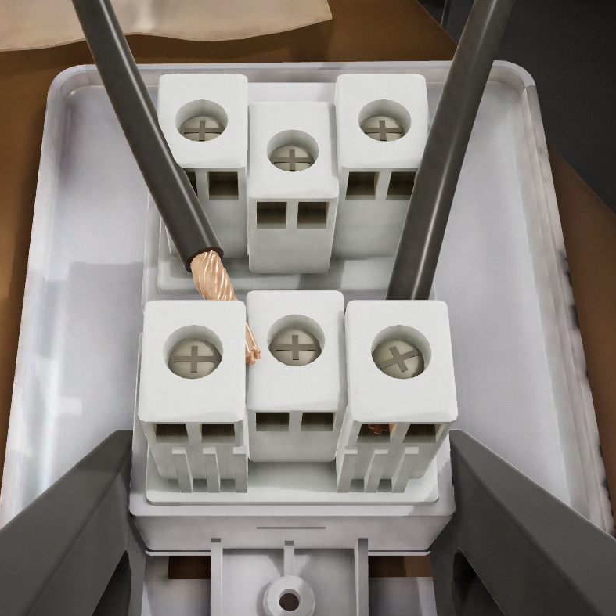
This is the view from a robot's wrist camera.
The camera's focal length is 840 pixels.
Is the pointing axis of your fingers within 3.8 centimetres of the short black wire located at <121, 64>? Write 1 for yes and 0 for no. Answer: 0
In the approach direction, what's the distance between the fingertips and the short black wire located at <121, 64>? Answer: 1.3 centimetres
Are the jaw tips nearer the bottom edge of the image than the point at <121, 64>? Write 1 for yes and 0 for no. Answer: 1
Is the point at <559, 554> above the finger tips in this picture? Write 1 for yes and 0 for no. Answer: 0
